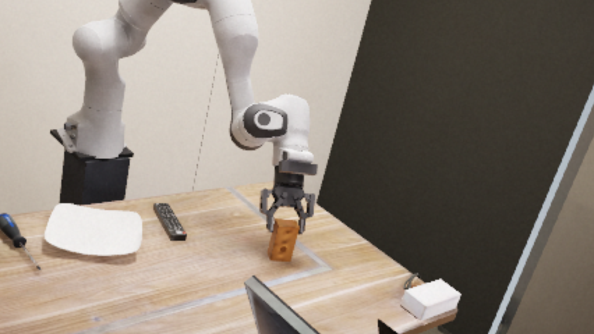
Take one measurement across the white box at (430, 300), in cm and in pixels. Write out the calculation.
Real span ~ 8.0 cm
Edge pixels: (425, 284), (436, 315)
Apparent span = sqrt((436 - 425)**2 + (315 - 284)**2) = 33 px
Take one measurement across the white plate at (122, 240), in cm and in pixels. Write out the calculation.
Real span ~ 21.4 cm
Edge pixels: (47, 225), (141, 237)
Apparent span = sqrt((141 - 47)**2 + (237 - 225)**2) = 95 px
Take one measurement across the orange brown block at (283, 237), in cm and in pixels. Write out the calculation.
Real span ~ 10.9 cm
Edge pixels: (277, 261), (288, 220)
Apparent span = sqrt((288 - 277)**2 + (261 - 220)**2) = 42 px
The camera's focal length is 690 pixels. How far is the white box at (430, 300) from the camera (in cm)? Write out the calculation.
Depth = focal length * real span / apparent span = 690 * 8.0 / 33 = 167.3 cm
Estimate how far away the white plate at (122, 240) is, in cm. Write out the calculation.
Depth = focal length * real span / apparent span = 690 * 21.4 / 95 = 155.4 cm
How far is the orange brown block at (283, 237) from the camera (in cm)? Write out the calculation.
Depth = focal length * real span / apparent span = 690 * 10.9 / 42 = 179.1 cm
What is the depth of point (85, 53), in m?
1.82
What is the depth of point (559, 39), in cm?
266.4
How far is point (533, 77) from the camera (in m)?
2.76
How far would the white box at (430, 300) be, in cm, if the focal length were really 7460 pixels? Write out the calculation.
Depth = focal length * real span / apparent span = 7460 * 8.0 / 33 = 1808.5 cm
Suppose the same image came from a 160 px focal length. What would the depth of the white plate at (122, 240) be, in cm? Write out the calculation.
Depth = focal length * real span / apparent span = 160 * 21.4 / 95 = 36.0 cm
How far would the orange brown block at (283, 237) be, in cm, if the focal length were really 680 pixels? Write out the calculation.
Depth = focal length * real span / apparent span = 680 * 10.9 / 42 = 176.5 cm
